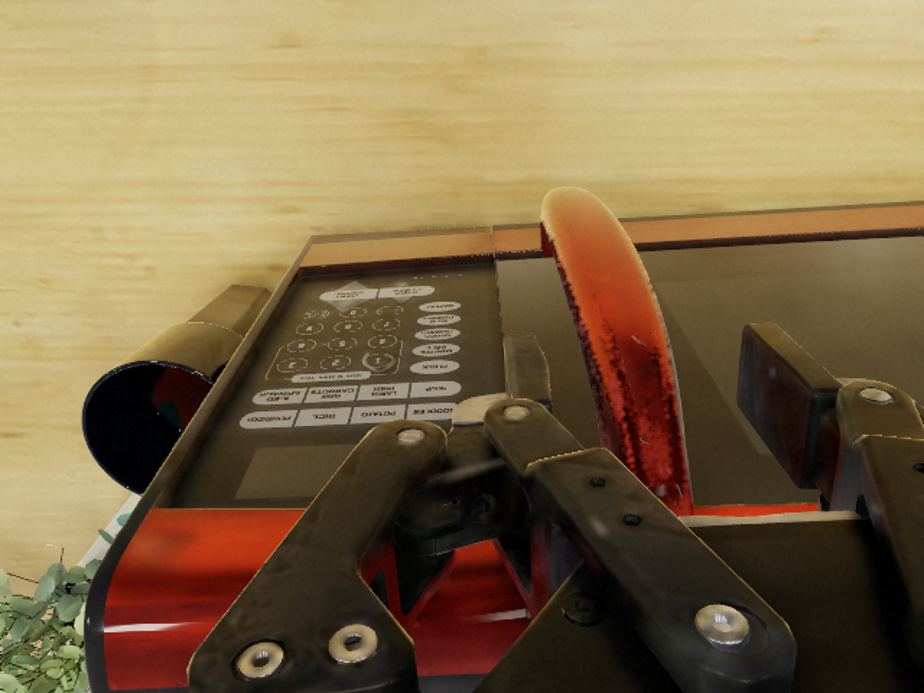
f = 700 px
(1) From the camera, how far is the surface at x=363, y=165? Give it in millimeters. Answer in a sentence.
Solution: Looking through the camera, the surface at x=363, y=165 is about 396 mm away.
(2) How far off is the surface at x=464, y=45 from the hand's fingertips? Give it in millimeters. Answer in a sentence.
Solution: The Euclidean distance from the gripper fingertips to the surface at x=464, y=45 is 260 mm.
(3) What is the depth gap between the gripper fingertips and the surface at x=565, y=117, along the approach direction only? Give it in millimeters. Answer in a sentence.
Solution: Ignoring sideways offset, the surface at x=565, y=117 is ahead of the fingertips along the gripper's axis by 248 mm.
